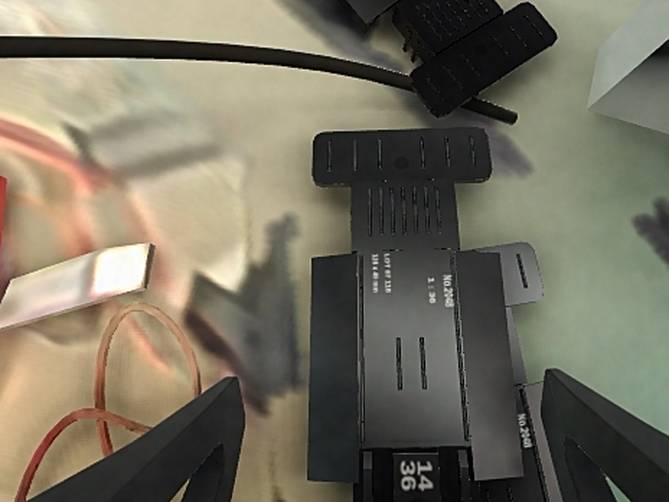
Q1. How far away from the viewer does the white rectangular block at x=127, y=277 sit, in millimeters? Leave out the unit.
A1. 137

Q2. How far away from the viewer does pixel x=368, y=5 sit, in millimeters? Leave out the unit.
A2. 144

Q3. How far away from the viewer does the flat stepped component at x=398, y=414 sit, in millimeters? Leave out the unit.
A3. 110

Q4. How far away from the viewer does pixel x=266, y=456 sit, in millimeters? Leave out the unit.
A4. 134

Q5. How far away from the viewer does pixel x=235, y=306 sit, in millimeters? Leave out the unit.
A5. 141

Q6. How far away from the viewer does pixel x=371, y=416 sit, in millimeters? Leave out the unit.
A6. 111

